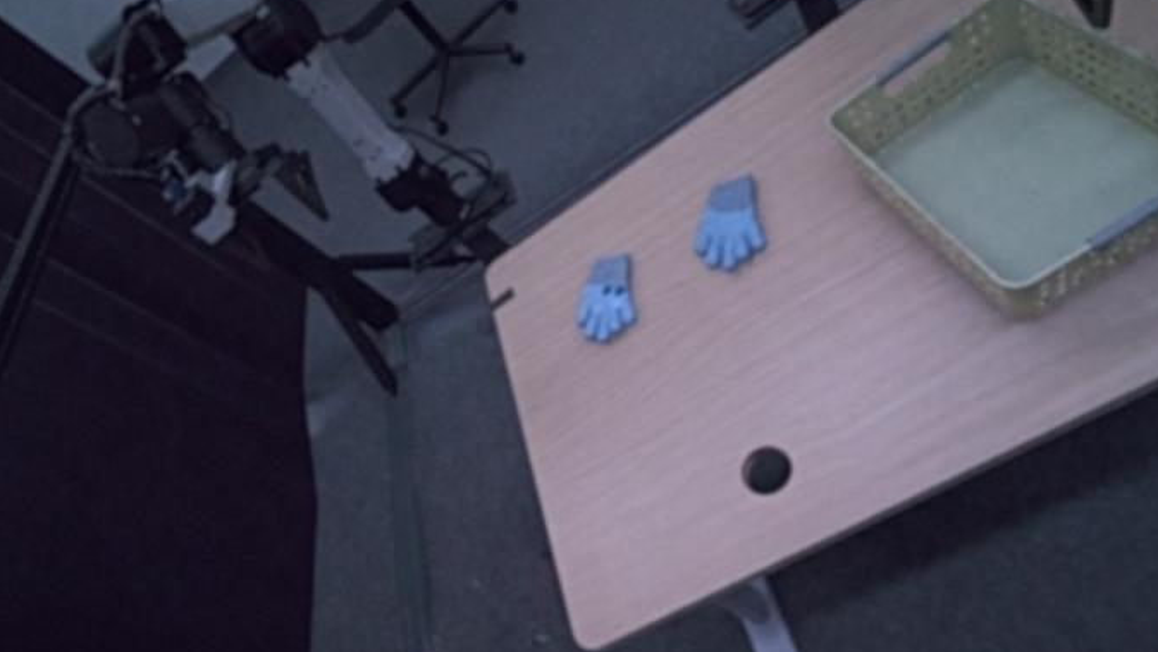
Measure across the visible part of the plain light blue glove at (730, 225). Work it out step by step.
Real size ≈ 7.0 cm
Opposite edges: (698, 232), (756, 220)
Apparent size = √((756 - 698)² + (232 - 220)²) = 59 px
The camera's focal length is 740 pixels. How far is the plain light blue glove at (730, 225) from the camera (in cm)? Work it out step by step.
Distance = focal length × real size / apparent size = 740 × 7.0 / 59 = 87.8 cm
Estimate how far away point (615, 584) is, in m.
0.755
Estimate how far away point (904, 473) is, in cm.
64.7
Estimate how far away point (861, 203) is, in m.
0.805
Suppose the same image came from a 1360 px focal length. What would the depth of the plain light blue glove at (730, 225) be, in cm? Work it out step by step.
Distance = focal length × real size / apparent size = 1360 × 7.0 / 59 = 161.4 cm
